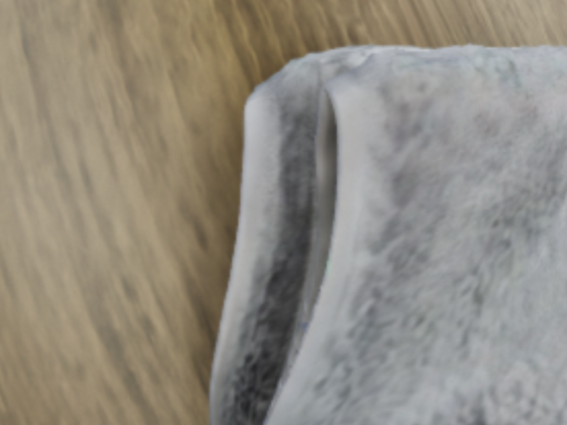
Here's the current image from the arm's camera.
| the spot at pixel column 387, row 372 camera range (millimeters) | 86 |
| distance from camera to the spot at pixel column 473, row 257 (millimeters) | 84 |
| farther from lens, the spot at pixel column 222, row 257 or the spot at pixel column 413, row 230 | spot at pixel column 222, row 257 |
